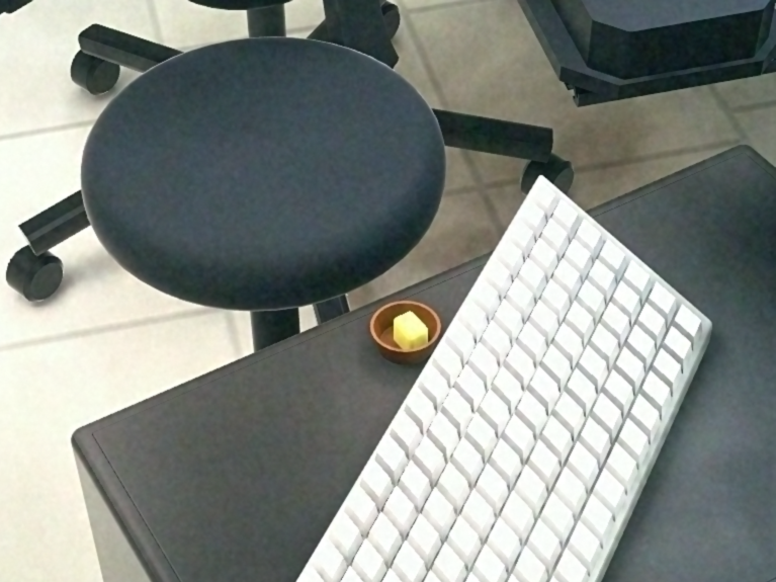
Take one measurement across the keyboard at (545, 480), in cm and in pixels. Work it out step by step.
True span ~ 14.0 cm
Edge pixels: (406, 397), (625, 528)
Span in the image = sqrt((625 - 406)**2 + (528 - 397)**2) = 255 px
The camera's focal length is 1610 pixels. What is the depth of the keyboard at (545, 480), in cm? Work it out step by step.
Depth = focal length * true span / span in the image = 1610 * 14.0 / 255 = 88.4 cm
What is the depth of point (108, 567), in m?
1.00
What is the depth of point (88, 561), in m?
1.49
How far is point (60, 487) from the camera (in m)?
1.55
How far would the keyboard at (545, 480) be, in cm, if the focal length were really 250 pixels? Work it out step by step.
Depth = focal length * true span / span in the image = 250 * 14.0 / 255 = 13.7 cm
